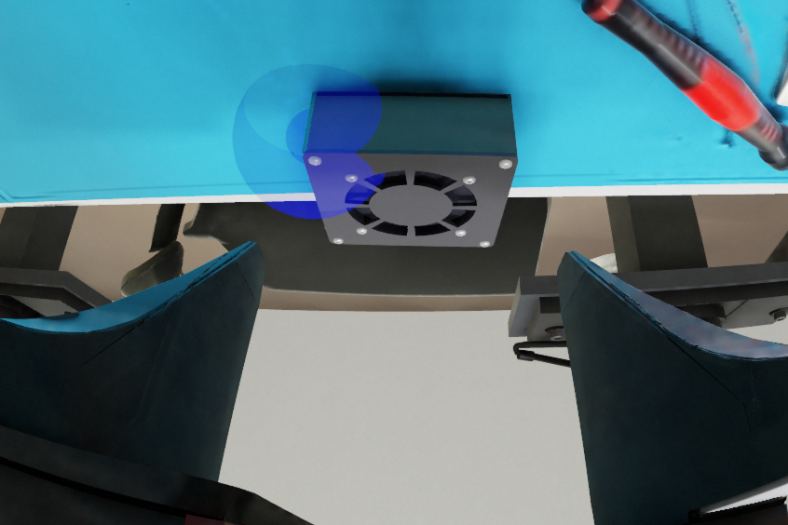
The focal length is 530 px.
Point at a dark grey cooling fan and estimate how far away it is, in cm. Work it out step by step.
Position in the image: (387, 185)
Edge pixels: (231, 139), (512, 182)
Apparent size = sqrt((512 - 231)^2 + (182 - 139)^2) = 284 px
Actual size: about 8.7 cm
Depth = focal length * actual size / apparent size = 530 * 8.7 / 284 = 16.2 cm
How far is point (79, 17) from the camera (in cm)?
13.2
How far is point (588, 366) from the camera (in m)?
0.12
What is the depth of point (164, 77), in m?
0.16
